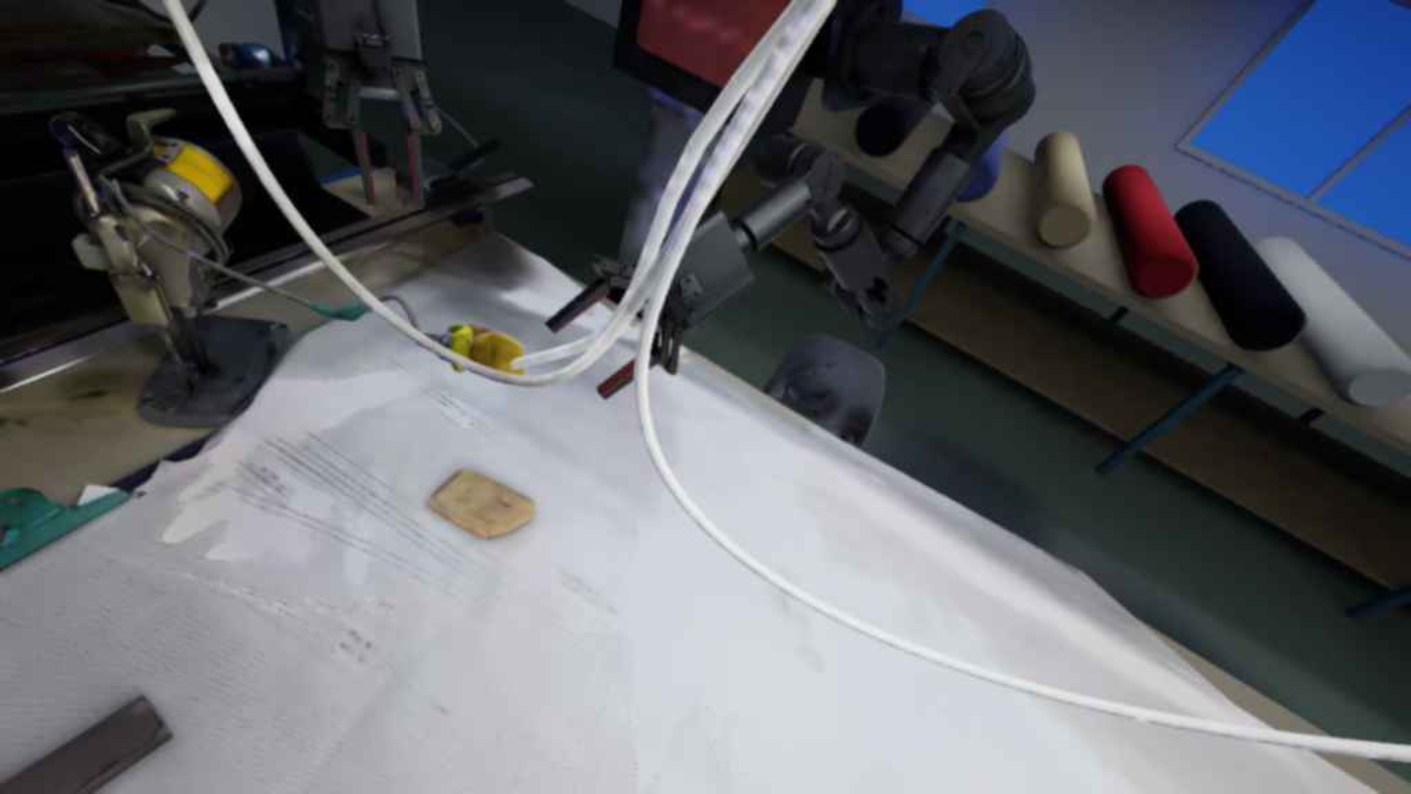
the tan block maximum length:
13 centimeters
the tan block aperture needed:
8 centimeters
